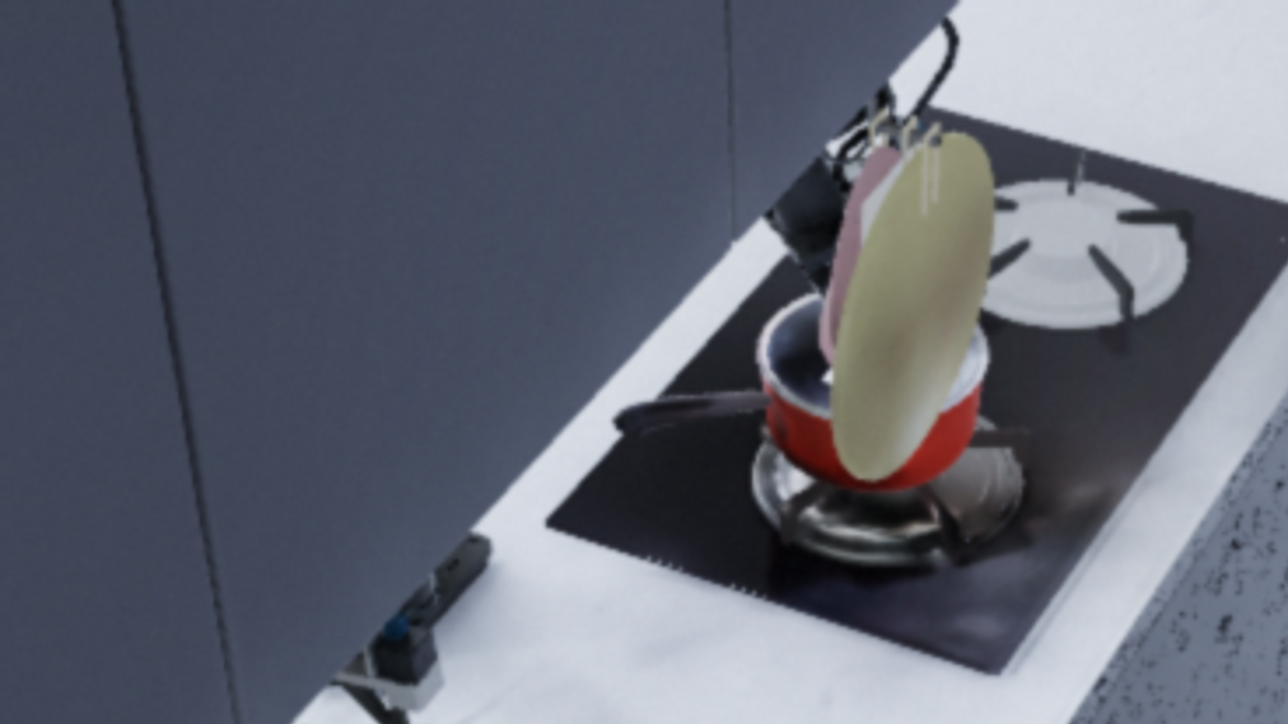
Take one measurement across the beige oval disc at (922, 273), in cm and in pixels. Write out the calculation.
True span ≈ 22.2 cm
Opposite edges: (855, 475), (968, 136)
Span in pixels = √((968 - 855)² + (475 - 136)²) = 357 px
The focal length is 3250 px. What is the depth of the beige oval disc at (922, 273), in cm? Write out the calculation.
Distance from the camera = focal length × true span / span in pixels = 3250 × 22.2 / 357 = 202.1 cm
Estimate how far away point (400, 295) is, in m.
1.42
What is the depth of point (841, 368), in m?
1.95
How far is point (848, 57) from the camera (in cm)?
179.6
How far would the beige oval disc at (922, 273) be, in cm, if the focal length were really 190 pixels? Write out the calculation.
Distance from the camera = focal length × true span / span in pixels = 190 × 22.2 / 357 = 11.8 cm
